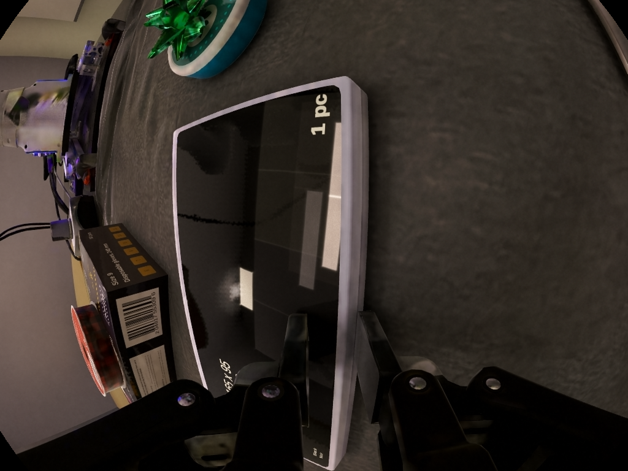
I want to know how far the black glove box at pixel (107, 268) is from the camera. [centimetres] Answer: 16.1
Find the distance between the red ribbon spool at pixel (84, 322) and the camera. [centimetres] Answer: 15.6
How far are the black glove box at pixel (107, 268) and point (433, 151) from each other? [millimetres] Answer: 234
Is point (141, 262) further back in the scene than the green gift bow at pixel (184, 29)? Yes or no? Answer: Yes
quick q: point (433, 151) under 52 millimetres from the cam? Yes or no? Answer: No
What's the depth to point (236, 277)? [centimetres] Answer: 10.8
